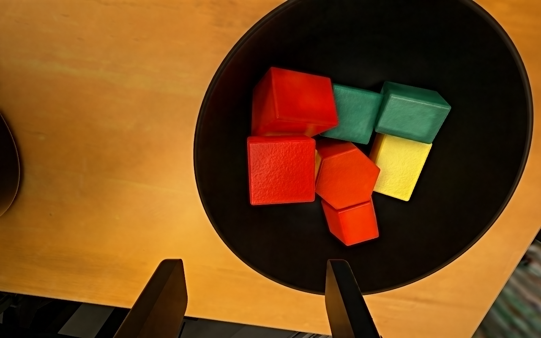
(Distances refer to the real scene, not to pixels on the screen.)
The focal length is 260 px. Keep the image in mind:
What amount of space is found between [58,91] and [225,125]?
132 millimetres

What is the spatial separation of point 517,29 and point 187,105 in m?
0.229

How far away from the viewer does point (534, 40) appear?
0.171 metres

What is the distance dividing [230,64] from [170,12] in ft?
0.281

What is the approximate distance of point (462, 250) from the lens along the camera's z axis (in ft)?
0.490

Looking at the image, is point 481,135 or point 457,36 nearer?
point 457,36

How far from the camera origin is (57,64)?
179 millimetres

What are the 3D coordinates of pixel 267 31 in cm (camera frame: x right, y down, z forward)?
(-0.1, -6.5, 12.2)

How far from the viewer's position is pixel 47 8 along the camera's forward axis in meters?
0.167

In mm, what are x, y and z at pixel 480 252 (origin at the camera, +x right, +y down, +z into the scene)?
(190, 76, 231)

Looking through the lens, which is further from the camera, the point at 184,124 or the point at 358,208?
the point at 184,124

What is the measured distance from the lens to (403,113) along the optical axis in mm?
143

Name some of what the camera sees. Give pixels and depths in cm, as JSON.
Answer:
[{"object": "small orange block", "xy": [360, 227], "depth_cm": 16.7}, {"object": "red block", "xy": [271, 164], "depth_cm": 13.5}, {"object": "green block", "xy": [407, 108], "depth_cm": 14.2}]

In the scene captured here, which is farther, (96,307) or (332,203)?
(96,307)

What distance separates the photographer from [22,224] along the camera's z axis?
225 millimetres

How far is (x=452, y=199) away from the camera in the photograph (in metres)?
0.166

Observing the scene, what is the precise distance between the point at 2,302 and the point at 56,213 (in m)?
0.187

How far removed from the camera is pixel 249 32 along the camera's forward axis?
11.0 cm
